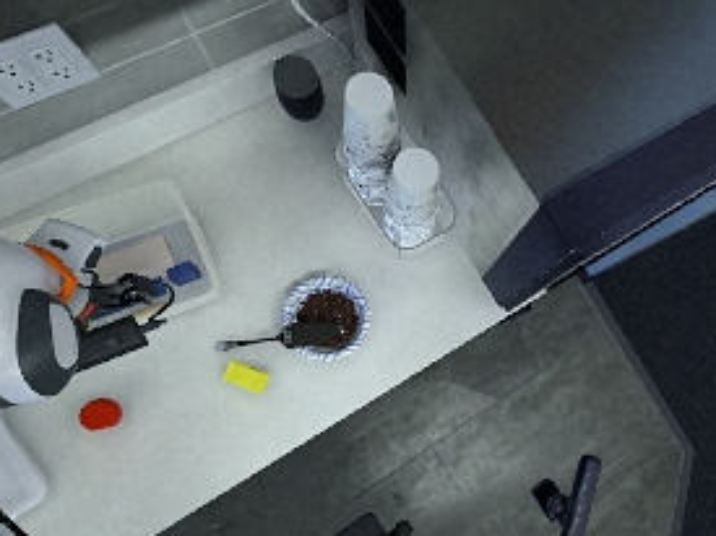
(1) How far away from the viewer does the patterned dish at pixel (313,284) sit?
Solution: 1008 mm
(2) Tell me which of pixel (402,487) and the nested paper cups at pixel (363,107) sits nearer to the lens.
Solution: the nested paper cups at pixel (363,107)
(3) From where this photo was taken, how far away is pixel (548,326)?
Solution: 1881 mm
